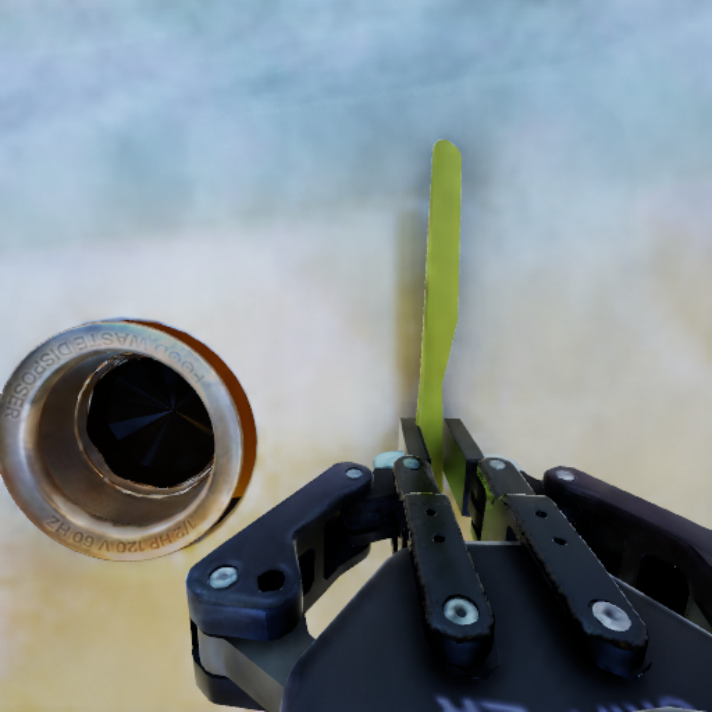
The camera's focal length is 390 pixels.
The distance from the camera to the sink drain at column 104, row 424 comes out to 23 cm.
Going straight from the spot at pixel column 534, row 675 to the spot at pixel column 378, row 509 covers 6 cm.
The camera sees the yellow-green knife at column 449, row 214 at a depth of 14 cm.
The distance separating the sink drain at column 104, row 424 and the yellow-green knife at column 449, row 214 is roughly 22 cm.
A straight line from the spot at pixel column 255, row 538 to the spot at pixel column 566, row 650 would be 6 cm long.
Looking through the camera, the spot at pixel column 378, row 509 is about 12 cm away.
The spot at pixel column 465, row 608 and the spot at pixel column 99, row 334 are 18 cm apart.
